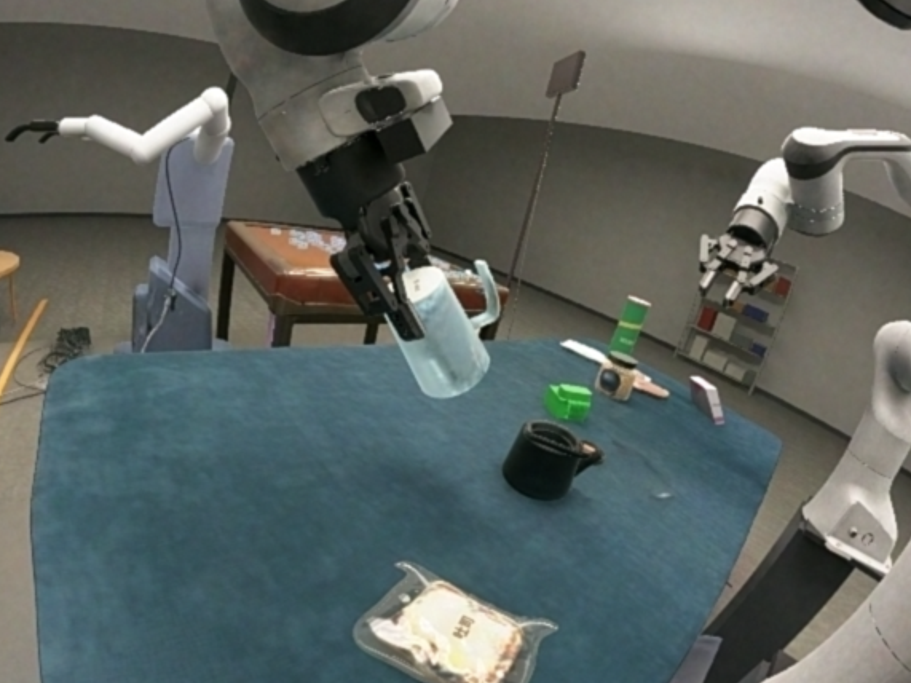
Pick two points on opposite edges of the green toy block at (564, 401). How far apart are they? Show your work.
True span: about 8.2 cm
Edge pixels: (544, 399), (590, 404)
Span in pixels = sqrt((590 - 544)^2 + (404 - 399)^2) = 46 px
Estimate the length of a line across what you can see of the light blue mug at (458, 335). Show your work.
True span: about 11.8 cm
Edge pixels: (423, 266), (480, 379)
Span in pixels = sqrt((480 - 423)^2 + (379 - 266)^2) = 127 px
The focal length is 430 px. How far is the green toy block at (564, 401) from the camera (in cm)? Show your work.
Distance = focal length * true span / span in pixels = 430 * 8.2 / 46 = 76.7 cm
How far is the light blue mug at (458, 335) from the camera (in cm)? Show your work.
Distance = focal length * true span / span in pixels = 430 * 11.8 / 127 = 40.0 cm
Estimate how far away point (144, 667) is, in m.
0.169
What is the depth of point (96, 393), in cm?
40.0
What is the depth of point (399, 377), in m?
0.708
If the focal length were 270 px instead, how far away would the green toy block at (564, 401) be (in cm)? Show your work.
Distance = focal length * true span / span in pixels = 270 * 8.2 / 46 = 48.1 cm
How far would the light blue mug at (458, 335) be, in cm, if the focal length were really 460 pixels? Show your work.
Distance = focal length * true span / span in pixels = 460 * 11.8 / 127 = 42.7 cm
